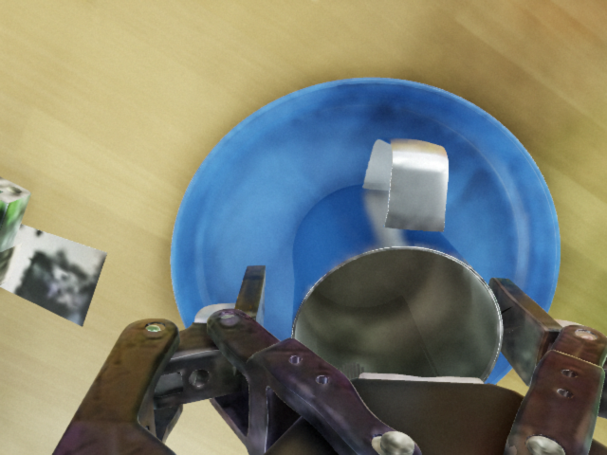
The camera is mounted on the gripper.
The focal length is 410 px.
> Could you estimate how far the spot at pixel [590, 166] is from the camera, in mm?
Estimated at 197 millimeters.
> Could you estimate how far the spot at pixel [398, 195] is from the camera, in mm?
Depth: 118 millimeters.
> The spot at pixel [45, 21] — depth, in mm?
It's 178 millimeters away.
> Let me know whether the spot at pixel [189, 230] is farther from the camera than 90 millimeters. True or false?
True.
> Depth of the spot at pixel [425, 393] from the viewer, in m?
0.091 meters, roughly.
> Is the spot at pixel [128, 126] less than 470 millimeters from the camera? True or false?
True.
